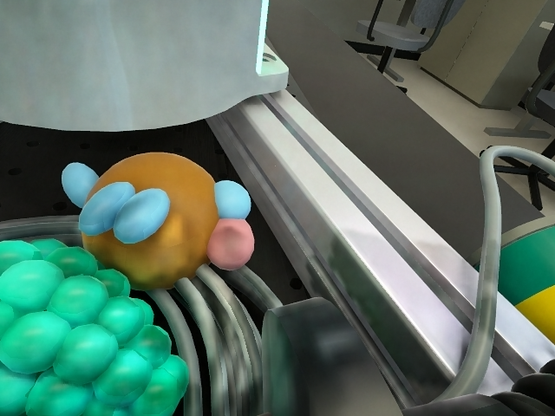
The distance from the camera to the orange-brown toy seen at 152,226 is 8.5 cm.
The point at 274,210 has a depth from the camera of 14.6 cm.
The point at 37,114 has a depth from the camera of 10.5 cm.
